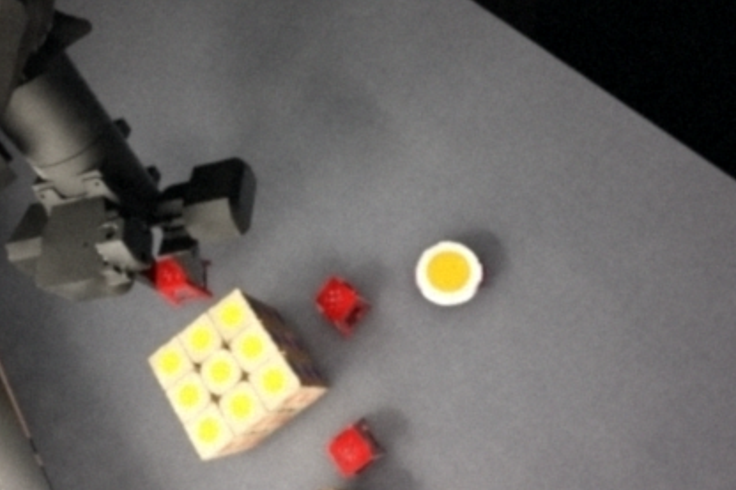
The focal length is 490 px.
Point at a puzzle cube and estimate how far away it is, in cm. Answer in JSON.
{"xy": [227, 379], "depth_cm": 34.5}
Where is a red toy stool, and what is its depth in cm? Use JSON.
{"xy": [177, 282], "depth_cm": 40.5}
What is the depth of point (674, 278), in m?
0.36
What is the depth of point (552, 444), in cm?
35.9
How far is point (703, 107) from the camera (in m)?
1.09
